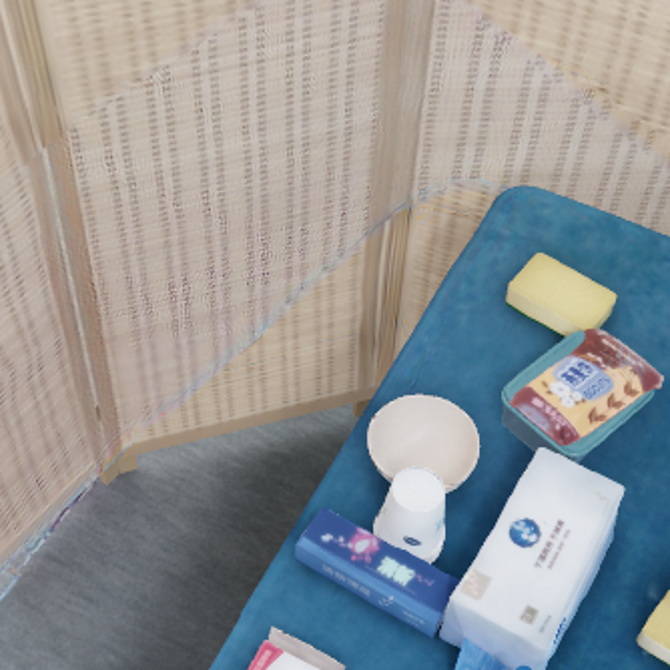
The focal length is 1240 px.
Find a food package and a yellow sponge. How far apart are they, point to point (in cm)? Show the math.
Food package: pixel (618, 378), depth ~ 131.0 cm
Yellow sponge: pixel (550, 291), depth ~ 144.1 cm
Gap across the image ~ 12.1 cm
Depth gap = 144.1 - 131.0 = 13.1 cm
Straight-line distance = sqrt(gap across the image**2 + depth gap**2) = sqrt(12.1**2 + 13.1**2) = 17.8 cm
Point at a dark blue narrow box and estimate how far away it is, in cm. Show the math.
Pixel: (368, 578)
Edges: (360, 597), (391, 543)
Apparent span = sqrt((391 - 360)**2 + (597 - 543)**2) = 62 px
Actual span ~ 6.3 cm
Depth = focal length * actual span / apparent span = 1240 * 6.3 / 62 = 126.0 cm
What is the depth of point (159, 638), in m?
2.070
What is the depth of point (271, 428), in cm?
229.2
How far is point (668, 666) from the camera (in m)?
1.234
